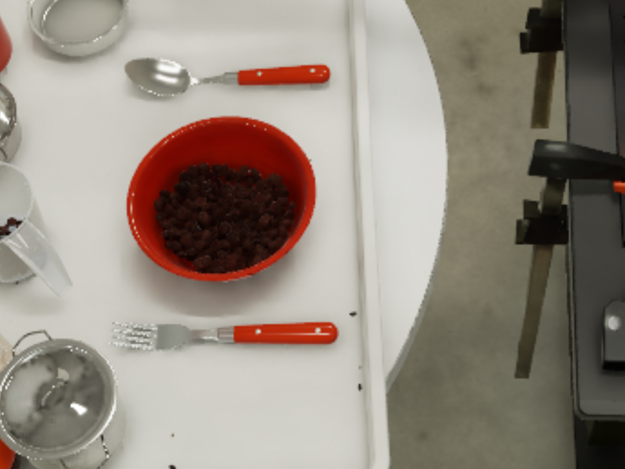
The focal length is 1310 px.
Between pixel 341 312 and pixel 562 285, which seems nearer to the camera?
pixel 341 312

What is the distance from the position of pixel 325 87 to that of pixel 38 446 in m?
0.43

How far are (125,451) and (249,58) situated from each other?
400mm

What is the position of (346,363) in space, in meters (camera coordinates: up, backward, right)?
(-0.107, -1.087, 0.029)

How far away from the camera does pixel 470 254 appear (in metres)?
1.94

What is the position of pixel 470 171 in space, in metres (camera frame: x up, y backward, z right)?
(0.098, -2.008, 0.242)

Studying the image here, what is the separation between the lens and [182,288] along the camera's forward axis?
3.722 ft

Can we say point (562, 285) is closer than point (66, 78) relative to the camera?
No

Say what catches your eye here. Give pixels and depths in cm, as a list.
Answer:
- red bowl [250, 140]: 115.6 cm
- fork [321, 332]: 108.8 cm

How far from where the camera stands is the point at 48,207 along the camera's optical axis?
46.76 inches

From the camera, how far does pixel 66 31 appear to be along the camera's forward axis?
128.2 cm

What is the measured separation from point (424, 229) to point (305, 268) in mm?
111

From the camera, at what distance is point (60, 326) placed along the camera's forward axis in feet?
3.70

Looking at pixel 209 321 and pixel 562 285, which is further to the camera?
pixel 562 285

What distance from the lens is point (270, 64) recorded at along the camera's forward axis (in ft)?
4.08

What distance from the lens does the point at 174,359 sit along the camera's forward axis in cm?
110.3

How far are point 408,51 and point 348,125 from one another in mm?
103

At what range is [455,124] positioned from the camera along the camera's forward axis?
2052 millimetres
